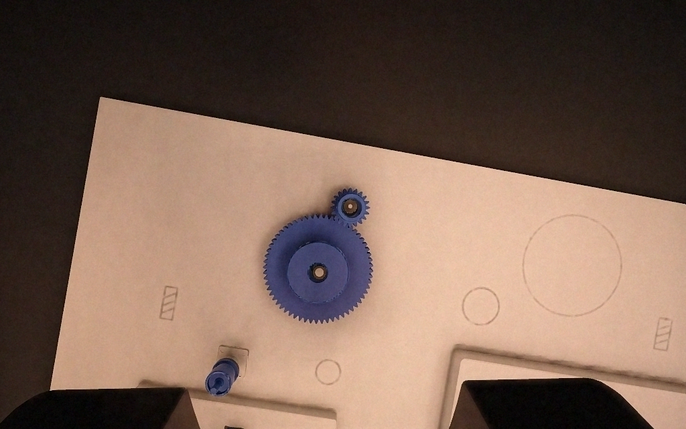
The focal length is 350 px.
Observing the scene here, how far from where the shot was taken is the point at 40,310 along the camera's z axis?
0.211m

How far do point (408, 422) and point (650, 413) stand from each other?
0.140 meters

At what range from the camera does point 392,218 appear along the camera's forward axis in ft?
0.698

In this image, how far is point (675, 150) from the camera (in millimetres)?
226

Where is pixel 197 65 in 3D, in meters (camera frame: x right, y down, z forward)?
(-0.087, -0.090, 0.213)

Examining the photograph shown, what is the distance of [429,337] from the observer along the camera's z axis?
0.704 ft

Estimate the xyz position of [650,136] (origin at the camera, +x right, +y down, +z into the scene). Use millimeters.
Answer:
(195, -50, 225)

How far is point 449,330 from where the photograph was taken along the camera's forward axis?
0.706 feet

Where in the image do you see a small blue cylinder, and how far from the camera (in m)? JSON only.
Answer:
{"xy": [227, 367], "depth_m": 0.189}

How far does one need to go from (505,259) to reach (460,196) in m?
0.047

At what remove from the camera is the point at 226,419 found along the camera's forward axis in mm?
202

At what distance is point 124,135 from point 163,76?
0.042 metres

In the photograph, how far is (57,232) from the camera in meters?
0.211

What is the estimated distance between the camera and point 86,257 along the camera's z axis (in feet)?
0.676

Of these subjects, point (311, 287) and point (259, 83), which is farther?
point (259, 83)

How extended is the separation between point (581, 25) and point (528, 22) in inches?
1.33
